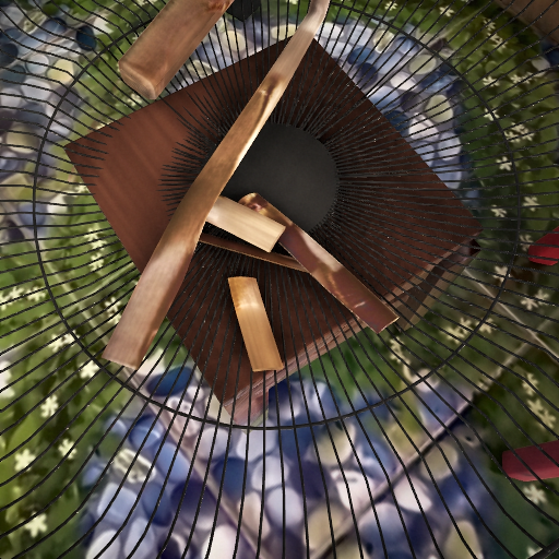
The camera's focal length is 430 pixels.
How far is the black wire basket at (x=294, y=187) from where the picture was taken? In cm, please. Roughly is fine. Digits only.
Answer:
30
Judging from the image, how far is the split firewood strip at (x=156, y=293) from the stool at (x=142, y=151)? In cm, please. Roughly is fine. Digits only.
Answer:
12
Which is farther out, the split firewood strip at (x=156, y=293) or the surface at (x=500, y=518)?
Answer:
surface at (x=500, y=518)
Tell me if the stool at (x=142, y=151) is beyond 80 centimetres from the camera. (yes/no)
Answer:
No
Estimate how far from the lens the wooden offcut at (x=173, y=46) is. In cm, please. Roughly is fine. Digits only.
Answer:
31
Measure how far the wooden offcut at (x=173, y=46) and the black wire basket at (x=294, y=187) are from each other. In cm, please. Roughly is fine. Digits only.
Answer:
13
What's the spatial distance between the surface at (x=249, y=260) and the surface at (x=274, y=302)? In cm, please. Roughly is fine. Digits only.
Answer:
3
